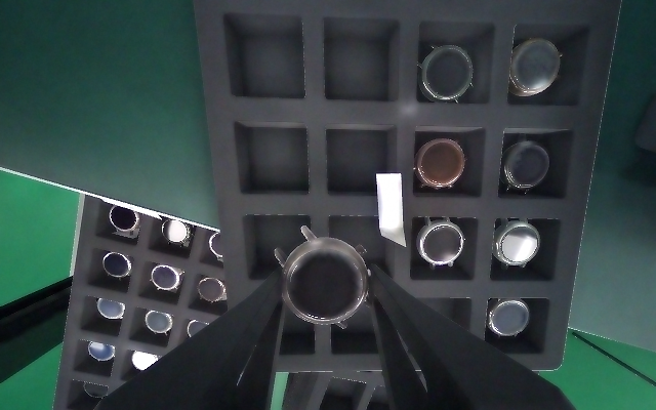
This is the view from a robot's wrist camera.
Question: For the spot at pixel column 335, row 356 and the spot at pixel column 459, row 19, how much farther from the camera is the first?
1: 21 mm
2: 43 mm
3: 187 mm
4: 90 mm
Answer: 2

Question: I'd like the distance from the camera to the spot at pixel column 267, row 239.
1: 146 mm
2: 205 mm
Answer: 2

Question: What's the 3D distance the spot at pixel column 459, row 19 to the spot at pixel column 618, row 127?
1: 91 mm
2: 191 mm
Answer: 2

